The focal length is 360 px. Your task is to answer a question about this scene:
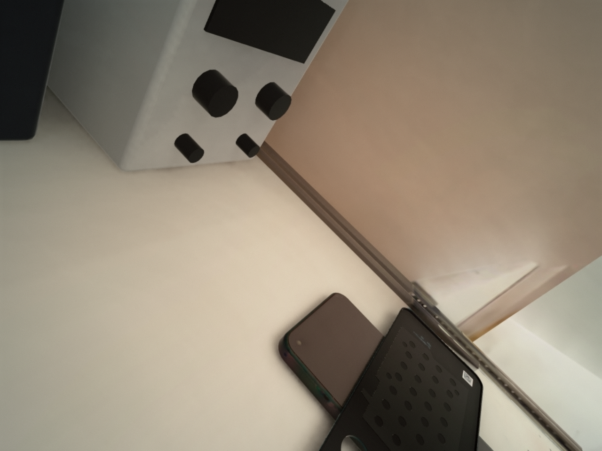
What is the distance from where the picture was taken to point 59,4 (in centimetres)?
15.7

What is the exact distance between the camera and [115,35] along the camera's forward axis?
0.633ft

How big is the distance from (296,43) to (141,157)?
0.125 meters

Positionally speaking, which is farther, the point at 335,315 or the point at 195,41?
the point at 335,315

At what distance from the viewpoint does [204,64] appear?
7.85 inches

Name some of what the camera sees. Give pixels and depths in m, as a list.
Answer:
- black phone back panel [408,376]: 0.213 m

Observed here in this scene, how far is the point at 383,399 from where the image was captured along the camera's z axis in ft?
0.617

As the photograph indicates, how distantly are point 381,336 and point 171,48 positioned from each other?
201 mm

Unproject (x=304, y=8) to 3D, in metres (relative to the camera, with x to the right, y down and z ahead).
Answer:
(0.002, -0.133, 0.222)

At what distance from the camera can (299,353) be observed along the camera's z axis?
181 millimetres

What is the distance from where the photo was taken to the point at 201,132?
24.1 cm

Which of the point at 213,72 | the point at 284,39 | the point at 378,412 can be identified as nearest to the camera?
the point at 378,412

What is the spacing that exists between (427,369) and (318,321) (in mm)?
82

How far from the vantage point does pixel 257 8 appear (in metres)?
0.194

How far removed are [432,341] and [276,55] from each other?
223 mm

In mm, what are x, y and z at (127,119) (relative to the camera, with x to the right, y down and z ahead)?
(-97, -59, 202)

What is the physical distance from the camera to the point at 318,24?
0.243 m

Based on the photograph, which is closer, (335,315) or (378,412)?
(378,412)
